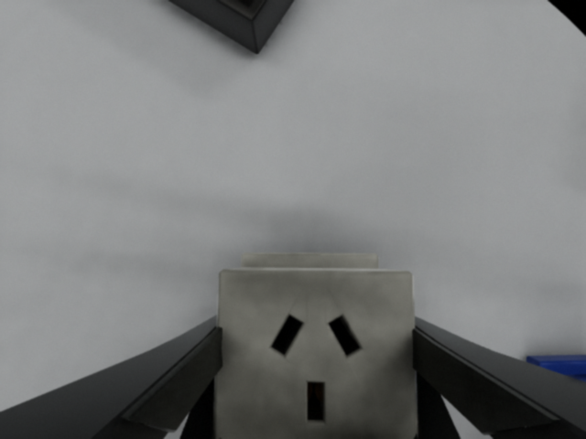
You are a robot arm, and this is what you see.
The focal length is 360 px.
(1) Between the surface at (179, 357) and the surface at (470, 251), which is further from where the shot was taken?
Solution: The surface at (470, 251)
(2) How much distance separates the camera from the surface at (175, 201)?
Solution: 152 mm
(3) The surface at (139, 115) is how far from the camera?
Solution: 155 mm
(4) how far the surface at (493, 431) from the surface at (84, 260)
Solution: 151 mm
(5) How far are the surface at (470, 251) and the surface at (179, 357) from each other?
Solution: 131 mm
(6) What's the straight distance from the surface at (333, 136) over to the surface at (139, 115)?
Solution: 83 mm
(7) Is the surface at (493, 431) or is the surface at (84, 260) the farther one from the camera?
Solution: The surface at (84, 260)
